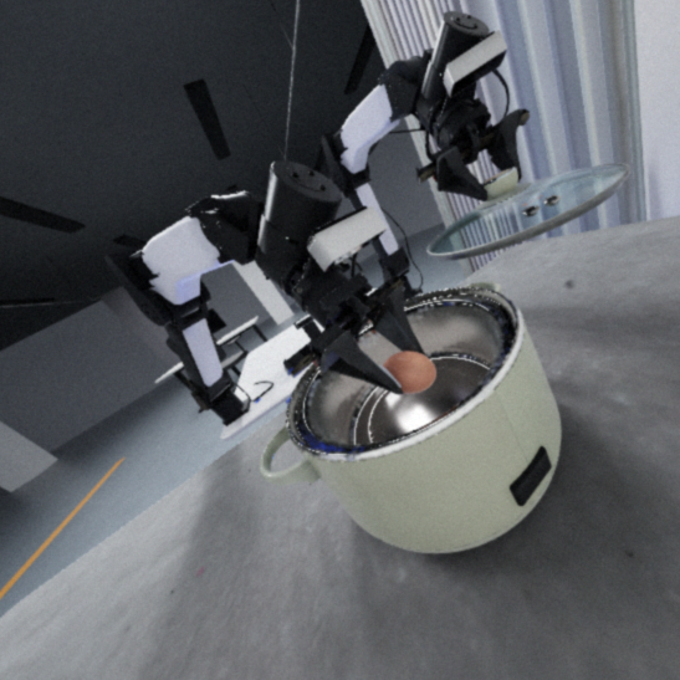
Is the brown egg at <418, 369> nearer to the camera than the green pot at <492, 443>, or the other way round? green pot
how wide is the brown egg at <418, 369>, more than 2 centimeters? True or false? true
